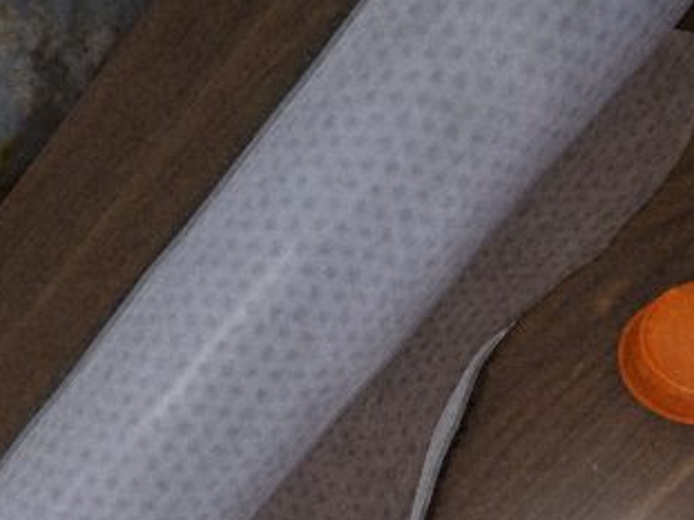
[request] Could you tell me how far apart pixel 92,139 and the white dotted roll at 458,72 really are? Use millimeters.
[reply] About 446 millimetres.
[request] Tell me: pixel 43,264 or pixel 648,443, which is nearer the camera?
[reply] Pixel 648,443.
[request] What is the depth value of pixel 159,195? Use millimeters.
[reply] About 449 millimetres.
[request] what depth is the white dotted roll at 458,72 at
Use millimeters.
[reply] About 207 millimetres.
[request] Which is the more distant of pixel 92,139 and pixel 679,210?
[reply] Pixel 92,139.
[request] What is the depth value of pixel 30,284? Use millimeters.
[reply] About 486 millimetres.
